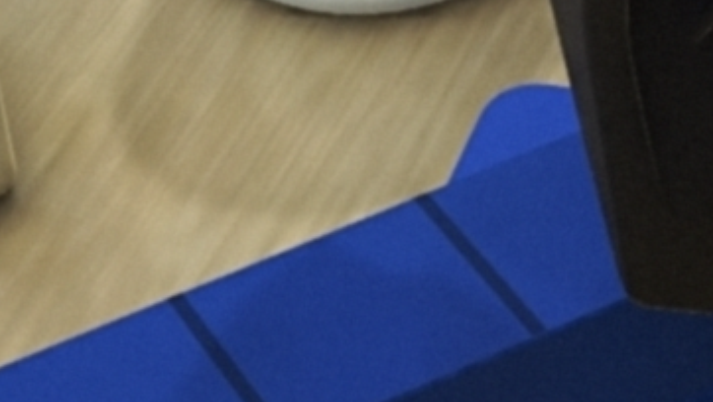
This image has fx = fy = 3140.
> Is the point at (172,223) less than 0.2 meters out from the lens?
No.
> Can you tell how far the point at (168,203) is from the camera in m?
0.584 meters.
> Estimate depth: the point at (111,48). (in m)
0.623 meters.
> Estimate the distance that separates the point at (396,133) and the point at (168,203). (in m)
0.046 meters.
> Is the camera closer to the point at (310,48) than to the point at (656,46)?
No.
